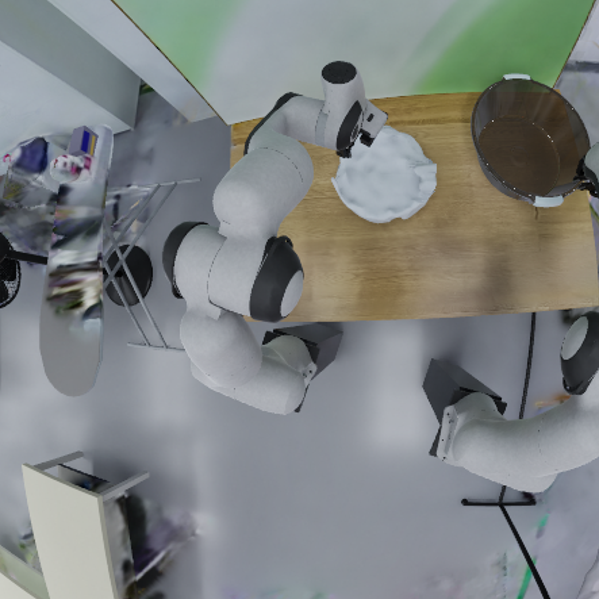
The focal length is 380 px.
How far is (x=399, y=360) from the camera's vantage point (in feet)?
5.715

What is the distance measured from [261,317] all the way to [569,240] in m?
1.000

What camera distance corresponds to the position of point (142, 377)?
205.9 centimetres

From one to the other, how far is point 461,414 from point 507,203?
24.04 inches

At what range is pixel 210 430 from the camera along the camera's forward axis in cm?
194.6

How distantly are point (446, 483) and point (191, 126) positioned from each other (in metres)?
2.430

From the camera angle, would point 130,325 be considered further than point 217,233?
Yes

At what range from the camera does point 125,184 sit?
2155 millimetres

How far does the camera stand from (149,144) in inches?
83.74

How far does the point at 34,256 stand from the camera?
1.397 m

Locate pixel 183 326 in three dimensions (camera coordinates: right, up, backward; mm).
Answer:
(-167, -41, -533)

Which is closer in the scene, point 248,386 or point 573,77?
point 248,386

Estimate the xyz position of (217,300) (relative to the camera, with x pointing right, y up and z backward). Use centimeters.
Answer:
(-11.3, -0.2, -51.2)

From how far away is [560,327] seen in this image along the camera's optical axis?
1558mm

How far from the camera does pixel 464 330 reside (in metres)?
1.676

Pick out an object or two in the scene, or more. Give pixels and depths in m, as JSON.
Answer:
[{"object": "dark translucent basin", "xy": [540, 156], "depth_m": 0.964}, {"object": "black clothes rail", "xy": [464, 502], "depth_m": 1.584}]

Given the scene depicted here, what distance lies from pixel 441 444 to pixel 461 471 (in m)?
0.869

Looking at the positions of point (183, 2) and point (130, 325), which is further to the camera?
point (130, 325)
